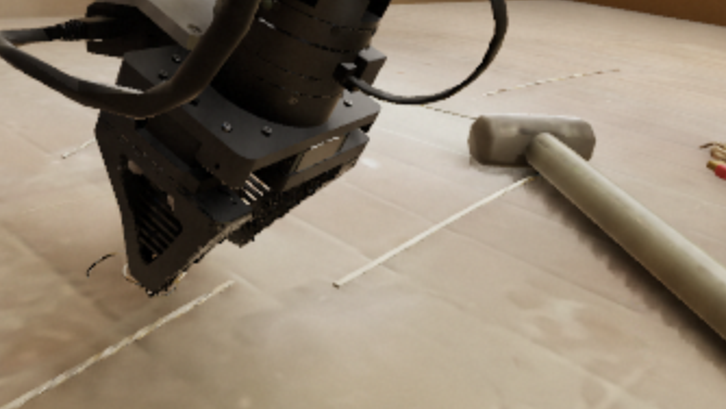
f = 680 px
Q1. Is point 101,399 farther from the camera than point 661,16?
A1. No

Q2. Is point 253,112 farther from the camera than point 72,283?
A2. No

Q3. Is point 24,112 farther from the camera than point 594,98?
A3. No

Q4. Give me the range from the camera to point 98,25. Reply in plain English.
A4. Looking through the camera, point 98,25 is about 270 millimetres away.

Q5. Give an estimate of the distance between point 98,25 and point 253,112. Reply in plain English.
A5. Point 253,112 lies at a distance from point 98,25 of about 84 millimetres.

